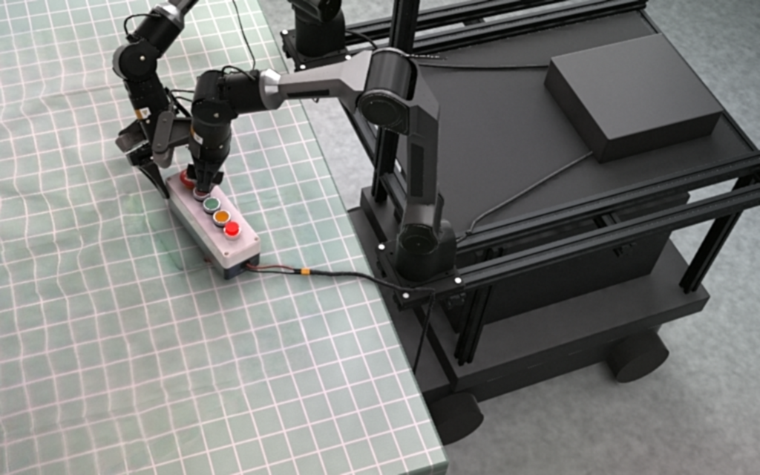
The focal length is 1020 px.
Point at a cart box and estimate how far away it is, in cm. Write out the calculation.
Pixel: (608, 93)
Edge pixels: (564, 114), (698, 78)
Size in pixels = sqrt((698 - 564)^2 + (114 - 78)^2) = 139 px
Real size: about 27.3 cm
Distance = focal length * real size / size in pixels = 1020 * 27.3 / 139 = 200.3 cm
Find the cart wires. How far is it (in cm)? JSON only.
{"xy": [523, 193], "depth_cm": 185.4}
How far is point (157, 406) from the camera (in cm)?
146.7
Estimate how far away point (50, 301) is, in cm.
155.8
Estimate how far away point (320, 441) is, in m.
1.46
